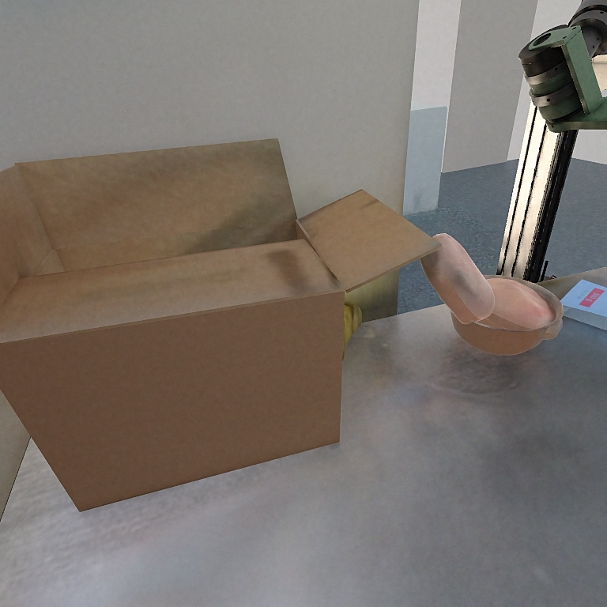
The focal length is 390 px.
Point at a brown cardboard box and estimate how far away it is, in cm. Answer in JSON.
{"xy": [198, 348], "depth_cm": 41.2}
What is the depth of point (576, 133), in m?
1.279
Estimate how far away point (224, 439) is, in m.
0.487
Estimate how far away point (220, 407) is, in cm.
46.0
